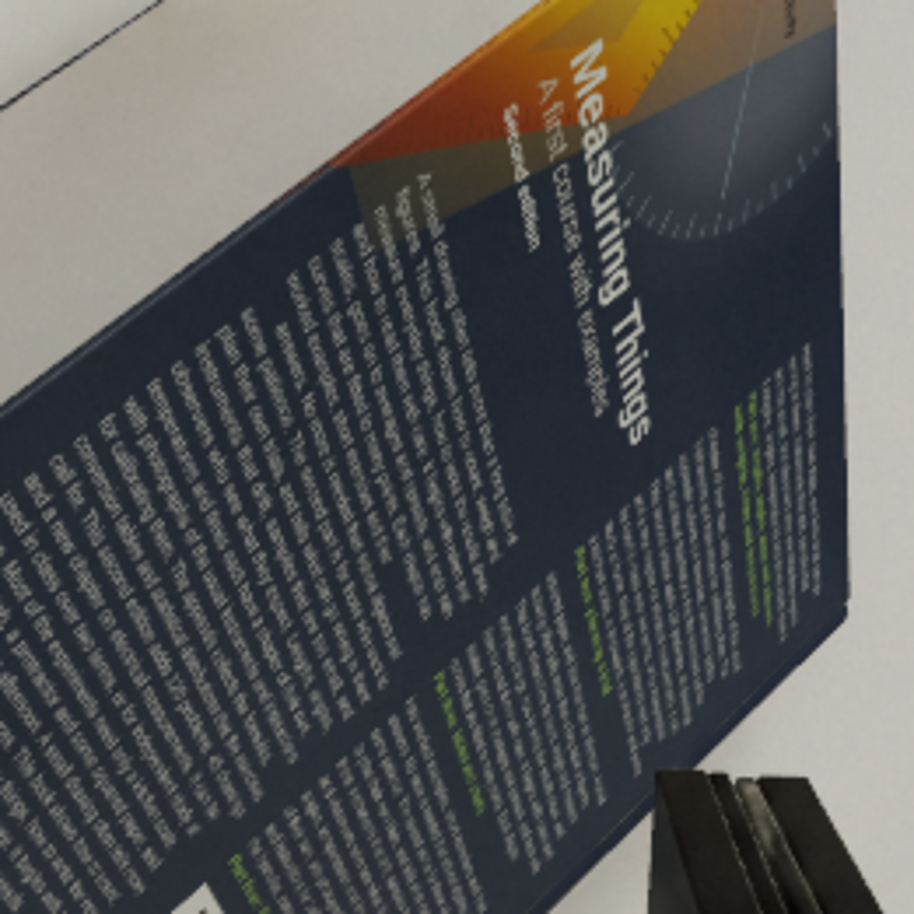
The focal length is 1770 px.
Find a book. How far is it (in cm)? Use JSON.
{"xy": [488, 516], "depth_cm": 30.5}
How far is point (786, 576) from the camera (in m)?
0.397
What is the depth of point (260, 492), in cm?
26.1
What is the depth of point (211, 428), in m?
0.248
